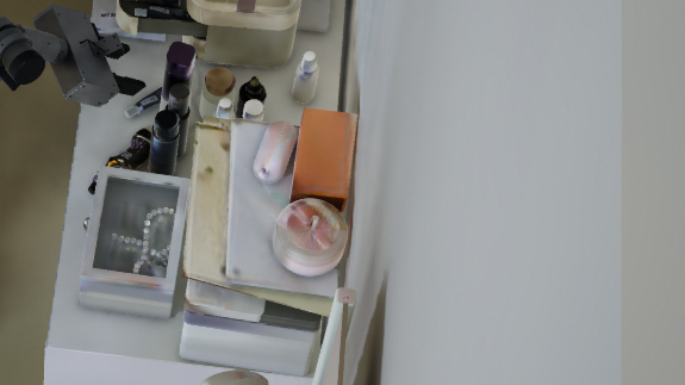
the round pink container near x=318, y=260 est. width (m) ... 0.10
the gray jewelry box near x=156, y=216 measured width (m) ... 0.15
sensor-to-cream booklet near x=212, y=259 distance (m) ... 3.32
